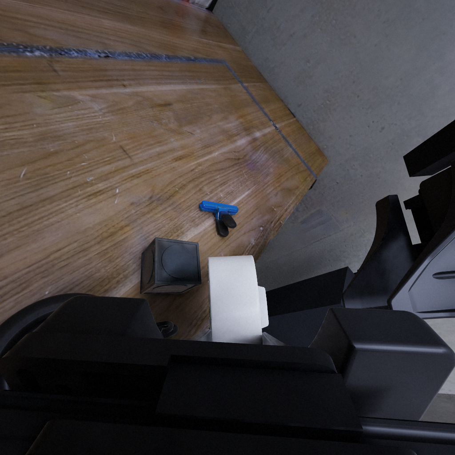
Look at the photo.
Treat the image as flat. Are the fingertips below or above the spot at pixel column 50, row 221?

below

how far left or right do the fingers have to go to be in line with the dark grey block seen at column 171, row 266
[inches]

3 in left

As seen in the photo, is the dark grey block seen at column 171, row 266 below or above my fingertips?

above

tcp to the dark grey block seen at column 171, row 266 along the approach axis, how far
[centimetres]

9 cm

